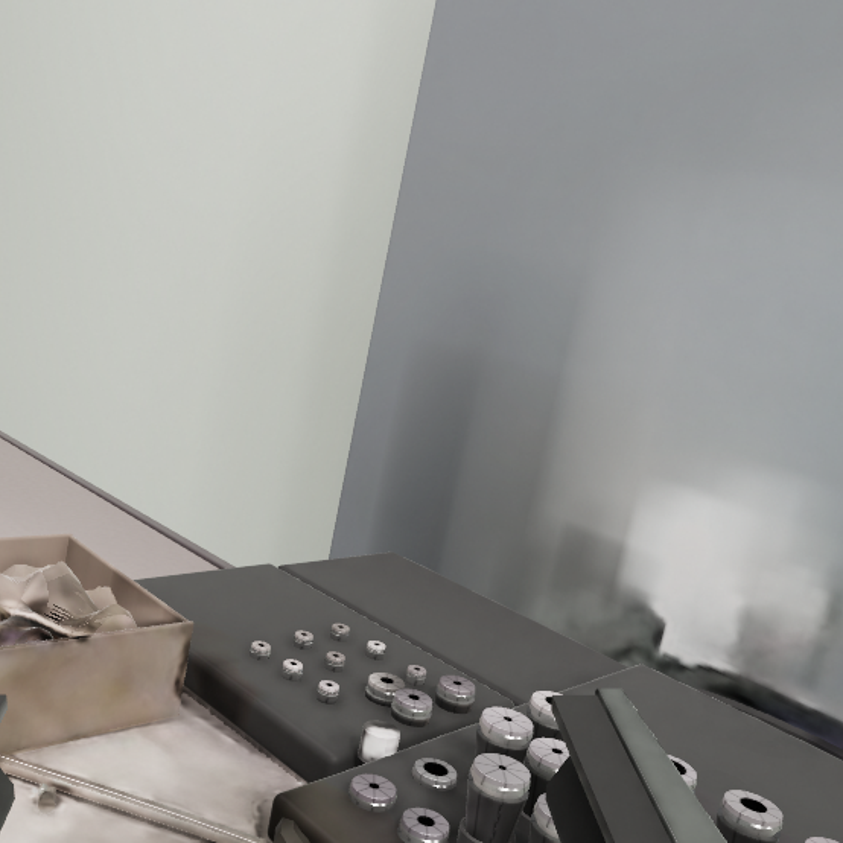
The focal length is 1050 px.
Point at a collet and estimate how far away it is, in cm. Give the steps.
Pixel: (376, 793)
Edges: (350, 785), (395, 800)
Apparent size = sqrt((395 - 350)^2 + (800 - 785)^2) = 47 px
Physical size: about 2.5 cm
Distance = focal length * physical size / apparent size = 1050 * 2.5 / 47 = 55.9 cm
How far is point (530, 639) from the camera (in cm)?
85.1
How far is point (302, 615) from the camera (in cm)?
80.3
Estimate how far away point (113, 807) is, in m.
0.560
